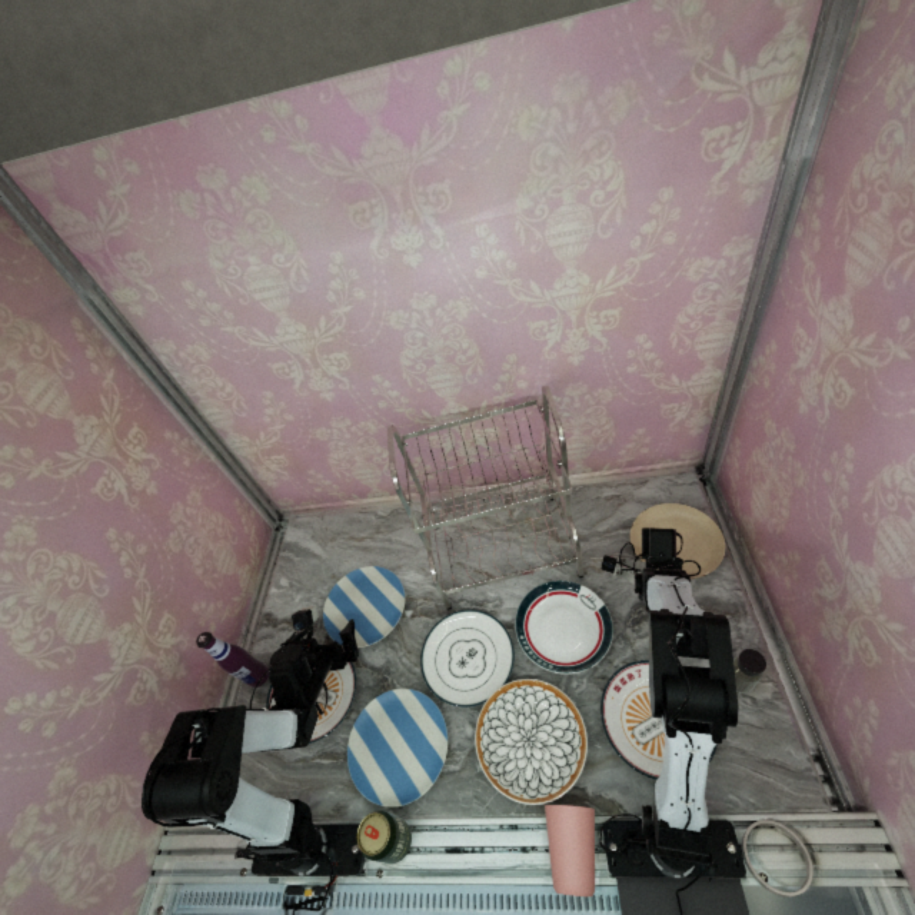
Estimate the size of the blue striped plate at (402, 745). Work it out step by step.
Physical size ~ 20.1 cm
Edges: (347, 748), (447, 748)
Size in the image = 447 - 347 = 100 px
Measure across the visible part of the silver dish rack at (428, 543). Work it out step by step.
Physical size ~ 32.1 cm
Edges: (410, 519), (569, 480)
Size in the image = sqrt((569 - 410)**2 + (519 - 480)**2) = 164 px
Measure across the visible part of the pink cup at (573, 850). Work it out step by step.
Physical size ~ 7.0 cm
Edges: (549, 850), (594, 850)
Size in the image = 594 - 549 = 45 px
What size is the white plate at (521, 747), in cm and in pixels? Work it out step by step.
Physical size ~ 20.4 cm
Edges: (474, 742), (587, 742)
Size in the image = 587 - 474 = 113 px
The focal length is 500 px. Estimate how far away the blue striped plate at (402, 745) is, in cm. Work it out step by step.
Distance = focal length * physical size / size in the image = 500 * 20.1 / 100 = 100.5 cm
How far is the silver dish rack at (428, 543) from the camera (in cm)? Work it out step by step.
Distance = focal length * physical size / size in the image = 500 * 32.1 / 164 = 97.9 cm
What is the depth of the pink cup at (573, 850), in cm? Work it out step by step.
Distance = focal length * physical size / size in the image = 500 * 7.0 / 45 = 77.8 cm
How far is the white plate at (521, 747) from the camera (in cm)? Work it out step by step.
Distance = focal length * physical size / size in the image = 500 * 20.4 / 113 = 90.3 cm
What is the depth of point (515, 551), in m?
1.21
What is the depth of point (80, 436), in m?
0.90
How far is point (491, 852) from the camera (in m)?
0.85
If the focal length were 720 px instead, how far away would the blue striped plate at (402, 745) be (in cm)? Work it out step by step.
Distance = focal length * physical size / size in the image = 720 * 20.1 / 100 = 144.7 cm
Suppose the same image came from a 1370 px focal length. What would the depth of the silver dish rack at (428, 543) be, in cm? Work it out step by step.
Distance = focal length * physical size / size in the image = 1370 * 32.1 / 164 = 268.2 cm
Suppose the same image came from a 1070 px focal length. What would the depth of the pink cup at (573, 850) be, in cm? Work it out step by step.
Distance = focal length * physical size / size in the image = 1070 * 7.0 / 45 = 166.4 cm
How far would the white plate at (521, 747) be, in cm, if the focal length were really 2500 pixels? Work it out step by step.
Distance = focal length * physical size / size in the image = 2500 * 20.4 / 113 = 451.3 cm
